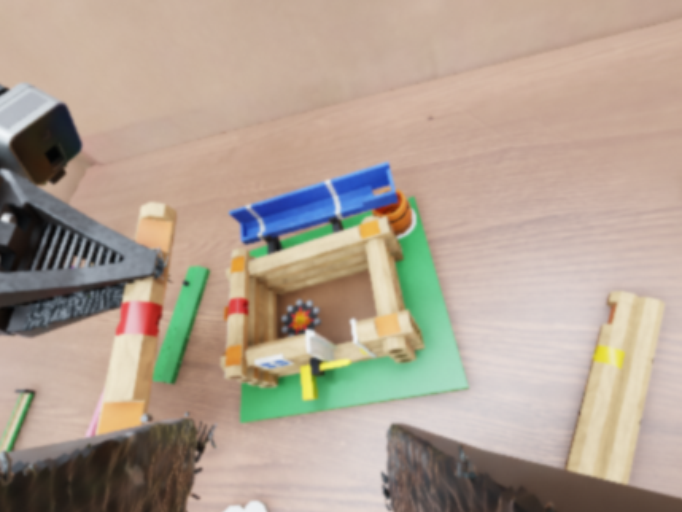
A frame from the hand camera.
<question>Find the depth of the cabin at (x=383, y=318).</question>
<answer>12.0 in.</answer>
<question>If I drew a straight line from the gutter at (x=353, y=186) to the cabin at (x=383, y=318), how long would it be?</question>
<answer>5.9 in.</answer>
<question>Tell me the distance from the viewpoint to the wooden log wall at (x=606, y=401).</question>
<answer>10.6 in.</answer>
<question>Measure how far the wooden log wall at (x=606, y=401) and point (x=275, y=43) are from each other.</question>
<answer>22.6 in.</answer>
